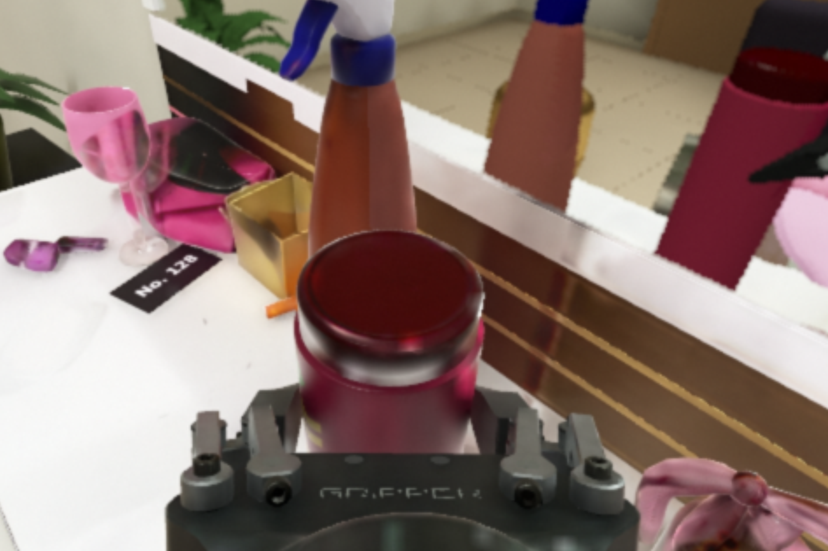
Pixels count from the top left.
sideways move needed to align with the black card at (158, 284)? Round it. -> left: 18 cm
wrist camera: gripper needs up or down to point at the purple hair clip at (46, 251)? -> up
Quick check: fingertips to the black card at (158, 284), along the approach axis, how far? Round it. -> 26 cm
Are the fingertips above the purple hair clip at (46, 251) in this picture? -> nope
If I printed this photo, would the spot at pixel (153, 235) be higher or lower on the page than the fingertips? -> higher
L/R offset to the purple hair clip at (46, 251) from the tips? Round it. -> left: 29 cm
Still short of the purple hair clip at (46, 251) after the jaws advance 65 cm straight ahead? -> nope
